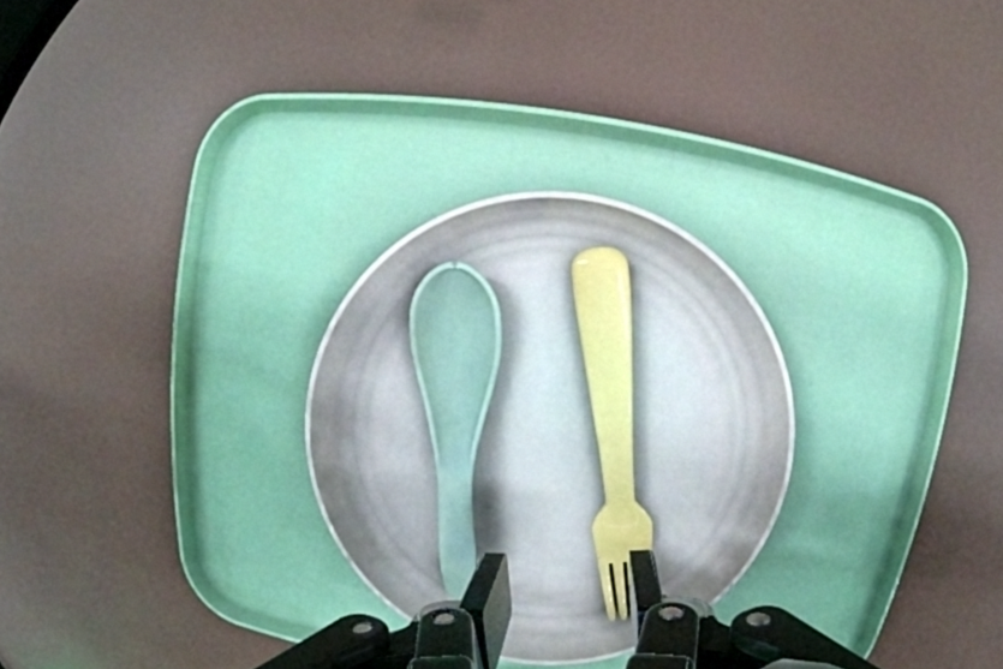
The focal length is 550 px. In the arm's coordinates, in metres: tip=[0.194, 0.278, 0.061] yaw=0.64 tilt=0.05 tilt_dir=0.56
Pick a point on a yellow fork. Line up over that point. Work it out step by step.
Yellow fork: pixel (599, 317)
Spot straight below the gripper: (567, 496)
Error right in the image ≈ 0.016 m
Error up in the image ≈ 0.075 m
Image right, in the arm's axes = (cos(yaw), sin(yaw)) = (cos(0.64), sin(0.64)) = (0.802, 0.597)
Image up, in the arm's axes = (-sin(yaw), cos(yaw)) = (-0.597, 0.802)
Move = error right × image right + error up × image up = 0.016 × (0.802, 0.597) + 0.075 × (-0.597, 0.802) = (-0.032, 0.070) m
New position = tip + move = (0.194, 0.278) + (-0.032, 0.070) = (0.162, 0.348) m
Distance to move = √((-0.032)² + 0.070²) = 0.077 m
Already lined up (within 0.02 m)? 0.077 ≥ 0.02, so no
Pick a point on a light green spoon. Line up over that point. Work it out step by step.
Light green spoon: pixel (472, 338)
Spot straight below the gripper: (567, 496)
Error right in the image ≈ -0.034 m
Error up in the image ≈ 0.070 m
Image right, in the arm's axes = (cos(yaw), sin(yaw)) = (cos(0.64), sin(0.64)) = (0.802, 0.597)
Image up, in the arm's axes = (-sin(yaw), cos(yaw)) = (-0.597, 0.802)
Move = error right × image right + error up × image up = -0.034 × (0.802, 0.597) + 0.070 × (-0.597, 0.802) = (-0.069, 0.036) m
New position = tip + move = (0.194, 0.278) + (-0.069, 0.036) = (0.125, 0.314) m
Distance to move = √((-0.069)² + 0.036²) = 0.078 m
Already lined up (within 0.02 m)? 0.078 ≥ 0.02, so no
